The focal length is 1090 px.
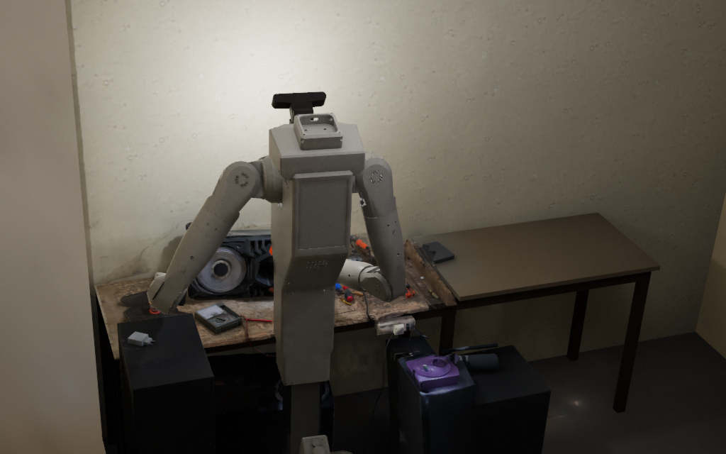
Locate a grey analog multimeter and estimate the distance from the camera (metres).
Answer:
(224, 318), 4.146 metres

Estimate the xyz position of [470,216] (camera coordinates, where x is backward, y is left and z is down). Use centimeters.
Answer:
(-487.3, -48.0, -4.9)

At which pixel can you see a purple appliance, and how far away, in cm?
(431,373), 416.0 cm

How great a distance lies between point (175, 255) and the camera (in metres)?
3.406

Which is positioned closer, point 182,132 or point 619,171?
point 182,132

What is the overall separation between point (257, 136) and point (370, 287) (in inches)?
35.69

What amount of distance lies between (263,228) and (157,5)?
104.7 centimetres

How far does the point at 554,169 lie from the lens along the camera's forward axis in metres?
4.913

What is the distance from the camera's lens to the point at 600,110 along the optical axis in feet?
15.919

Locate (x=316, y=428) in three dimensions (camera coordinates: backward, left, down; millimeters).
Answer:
(-3940, 168, 728)

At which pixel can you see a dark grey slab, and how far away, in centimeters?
[439,254], 464.3 centimeters

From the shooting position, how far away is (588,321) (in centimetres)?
541.6

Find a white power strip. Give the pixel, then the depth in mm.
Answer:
(391, 325), 4279 mm

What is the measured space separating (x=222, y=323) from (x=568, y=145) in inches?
70.55

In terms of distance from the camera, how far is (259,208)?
4490 mm

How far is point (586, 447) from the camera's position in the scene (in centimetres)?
482.6

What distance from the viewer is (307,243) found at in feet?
11.029

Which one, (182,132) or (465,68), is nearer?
(182,132)

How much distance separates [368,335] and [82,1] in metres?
1.990

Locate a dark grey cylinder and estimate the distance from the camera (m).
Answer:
[473, 363], 4.397 m

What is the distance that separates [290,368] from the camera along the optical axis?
3767 millimetres

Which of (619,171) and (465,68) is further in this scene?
(619,171)
